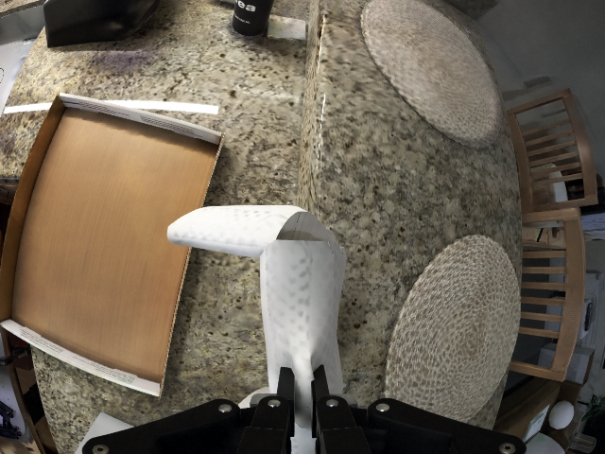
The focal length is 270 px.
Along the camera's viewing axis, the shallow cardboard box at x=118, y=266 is 34.5 cm out.
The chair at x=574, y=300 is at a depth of 45.2 cm.
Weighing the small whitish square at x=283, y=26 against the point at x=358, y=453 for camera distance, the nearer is the point at x=358, y=453.
